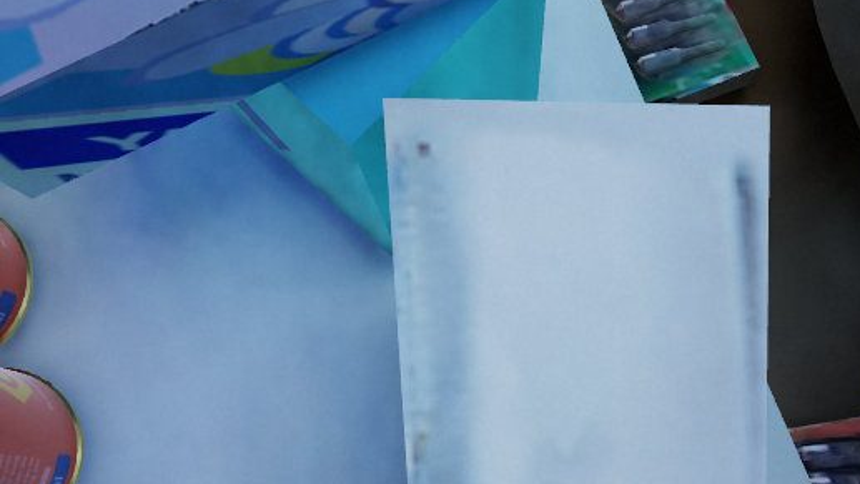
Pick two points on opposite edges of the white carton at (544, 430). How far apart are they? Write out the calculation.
Actual size ≈ 5.7 cm
Edge pixels: (404, 430), (766, 430)
Size in pixels = 766 - 404 = 362 px
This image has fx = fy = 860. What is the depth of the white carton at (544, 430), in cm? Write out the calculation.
Distance from the camera = focal length × actual size / size in pixels = 860 × 5.7 / 362 = 13.5 cm
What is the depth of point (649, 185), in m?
0.14
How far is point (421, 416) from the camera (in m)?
0.13
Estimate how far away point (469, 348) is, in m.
0.14
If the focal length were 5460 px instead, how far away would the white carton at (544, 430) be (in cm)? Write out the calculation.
Distance from the camera = focal length × actual size / size in pixels = 5460 × 5.7 / 362 = 86.0 cm
